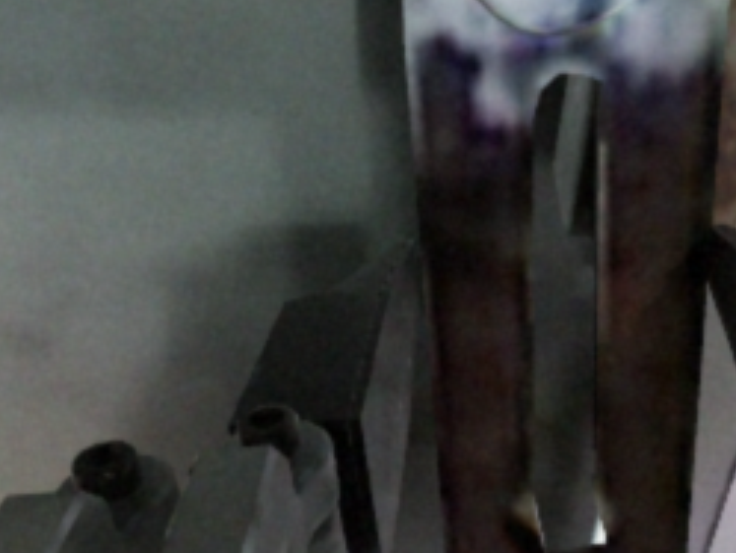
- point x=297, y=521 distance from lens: 7.1 cm.
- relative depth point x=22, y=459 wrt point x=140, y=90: 4.6 cm.
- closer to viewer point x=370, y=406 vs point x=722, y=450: Point x=370, y=406.
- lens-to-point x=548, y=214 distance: 19.7 cm.
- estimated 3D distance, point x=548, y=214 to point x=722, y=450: 7.5 cm.
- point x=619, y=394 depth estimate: 14.2 cm.
